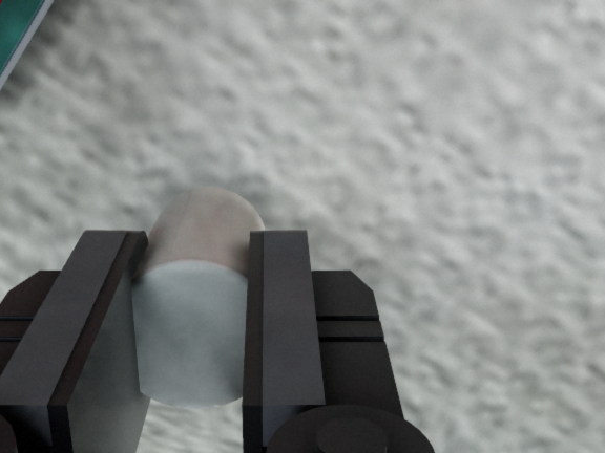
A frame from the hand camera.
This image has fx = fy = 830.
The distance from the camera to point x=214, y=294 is 0.091 metres.
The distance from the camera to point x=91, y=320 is 0.077 metres.
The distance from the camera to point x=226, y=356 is 0.094 metres.
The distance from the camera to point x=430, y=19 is 0.116 metres.
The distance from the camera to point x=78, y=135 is 0.125 metres.
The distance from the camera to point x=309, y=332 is 0.075 metres.
